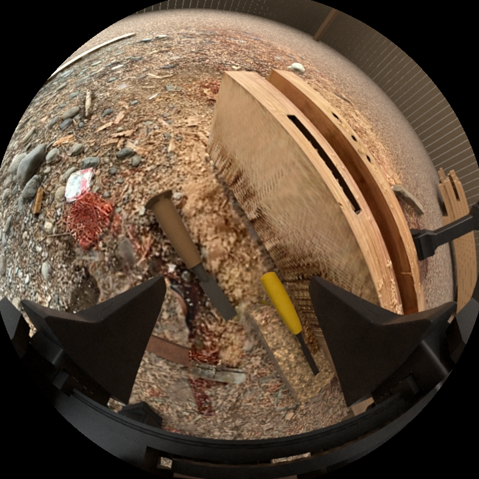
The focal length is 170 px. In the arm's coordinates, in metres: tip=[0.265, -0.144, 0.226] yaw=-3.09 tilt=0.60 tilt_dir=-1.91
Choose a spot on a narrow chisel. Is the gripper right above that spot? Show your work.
Narrow chisel: at (274, 294)
Going straight down, the gripper lands at: (210, 278)
Offset right in the image: about 0.081 m
Offset up in the image: about -0.020 m
Image right, in the arm's axes = (cos(yaw), sin(yaw)) = (cos(-3.09), sin(-3.09)) = (-0.999, -0.052)
Image up, in the arm's axes = (-sin(yaw), cos(yaw)) = (0.052, -0.999)
Move = offset right * image right + offset up * image up = 0.081 * (-0.999, -0.052) + (-0.020) * (0.052, -0.999) = (-0.082, 0.016) m
Goal = tip + move = (0.265, -0.144) + (-0.082, 0.016) = (0.183, -0.128) m
Length of the move = sqrt((-0.082)^2 + 0.016^2) = 0.084 m
Lined up (within 0.02 m)? 0.084 >= 0.02, so no
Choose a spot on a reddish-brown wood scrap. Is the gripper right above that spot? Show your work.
Reddish-brown wood scrap: at (200, 358)
Going straight down, the gripper lands at: (210, 278)
Offset right in the image: about -0.019 m
Offset up in the image: about -0.136 m
Image right, in the arm's axes = (cos(yaw), sin(yaw)) = (cos(-3.09), sin(-3.09)) = (-0.999, -0.052)
Image up, in the arm's axes = (-sin(yaw), cos(yaw)) = (0.052, -0.999)
Move = offset right * image right + offset up * image up = -0.019 * (-0.999, -0.052) + (-0.136) * (0.052, -0.999) = (0.012, 0.137) m
Goal = tip + move = (0.265, -0.144) + (0.012, 0.137) = (0.277, -0.007) m
Length of the move = sqrt(0.012^2 + 0.137^2) = 0.138 m
Lined up (within 0.02 m)? 0.138 >= 0.02, so no
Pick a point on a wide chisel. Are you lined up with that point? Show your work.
Wide chisel: at (161, 212)
Going straight down, the gripper lands at: (210, 278)
Offset right in the image: about -0.079 m
Offset up in the image: about 0.094 m
Image right, in the arm's axes = (cos(yaw), sin(yaw)) = (cos(-3.09), sin(-3.09)) = (-0.999, -0.052)
Image up, in the arm's axes = (-sin(yaw), cos(yaw)) = (0.052, -0.999)
Move = offset right * image right + offset up * image up = -0.079 * (-0.999, -0.052) + 0.094 * (0.052, -0.999) = (0.084, -0.090) m
Goal = tip + move = (0.265, -0.144) + (0.084, -0.090) = (0.349, -0.234) m
Length of the move = sqrt(0.084^2 + (-0.090)^2) = 0.123 m
Lined up (within 0.02 m)? 0.123 >= 0.02, so no
